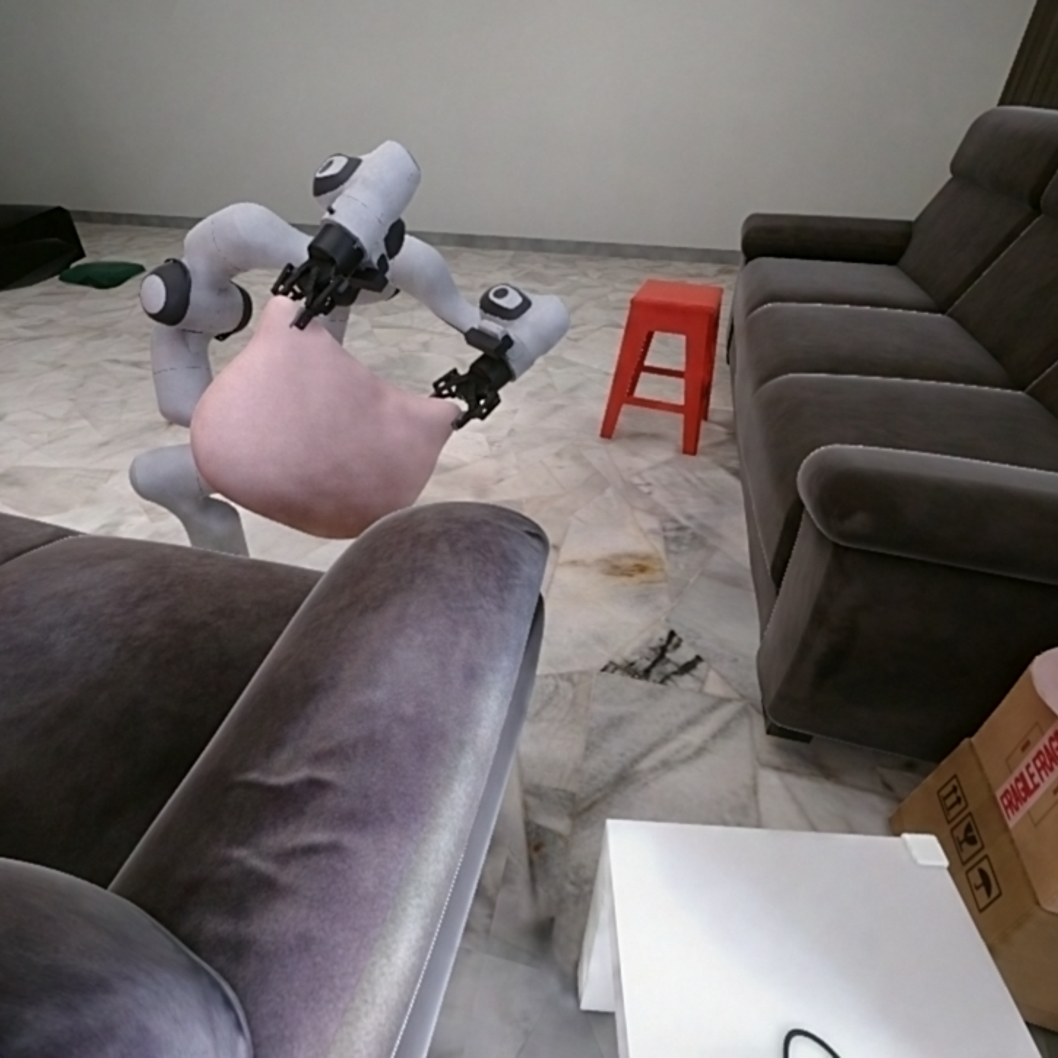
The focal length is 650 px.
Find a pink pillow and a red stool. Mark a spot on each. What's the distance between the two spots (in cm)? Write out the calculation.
Pink pillow: at (326, 463), depth ≈ 100.9 cm
Red stool: at (684, 311), depth ≈ 189.9 cm
Offset in the image plane ≈ 97.0 cm
Depth offset = 189.9 − 100.9 = 89.0 cm
Distance = √(offset in the image plane² + depth offset²) = √(97.0² + 89.0²) = 131.6 cm
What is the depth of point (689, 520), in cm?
178.1
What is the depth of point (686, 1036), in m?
0.548
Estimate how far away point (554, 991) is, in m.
0.872
